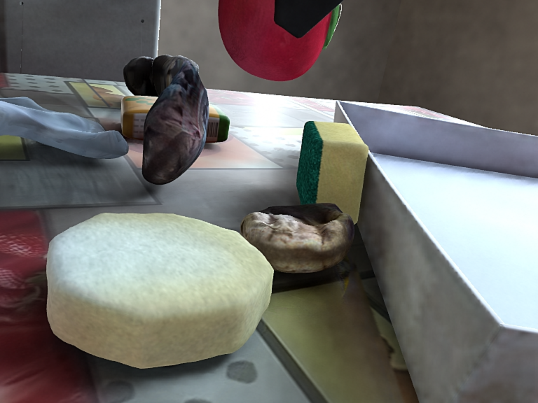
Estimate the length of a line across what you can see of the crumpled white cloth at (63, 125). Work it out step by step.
Actual span ≈ 2.1 cm
Endpoints: (58, 148), (67, 112)
Span in pixels = √((67 − 58)² + (148 − 112)²) = 37 px
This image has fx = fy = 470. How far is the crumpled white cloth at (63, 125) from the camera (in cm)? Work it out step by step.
Depth = focal length × actual span / span in pixels = 470 × 2.1 / 37 = 26.7 cm
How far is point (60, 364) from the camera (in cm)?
12.7
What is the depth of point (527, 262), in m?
0.231
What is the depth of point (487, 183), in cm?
35.9
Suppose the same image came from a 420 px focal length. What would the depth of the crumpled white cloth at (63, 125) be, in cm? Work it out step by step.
Depth = focal length × actual span / span in pixels = 420 × 2.1 / 37 = 23.8 cm
